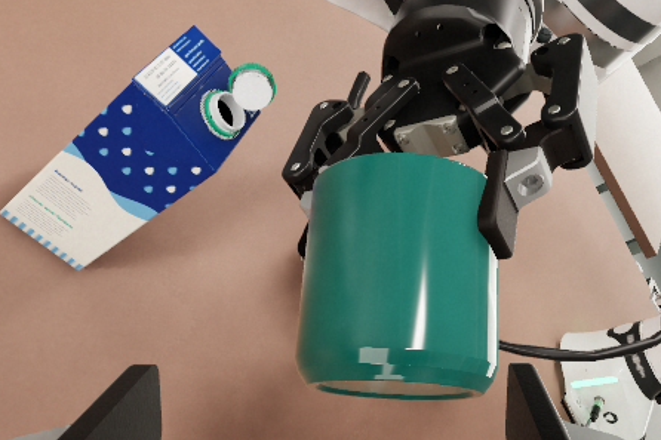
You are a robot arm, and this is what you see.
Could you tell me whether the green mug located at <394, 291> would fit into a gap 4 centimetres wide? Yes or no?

no

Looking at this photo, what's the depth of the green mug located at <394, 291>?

~181 millimetres

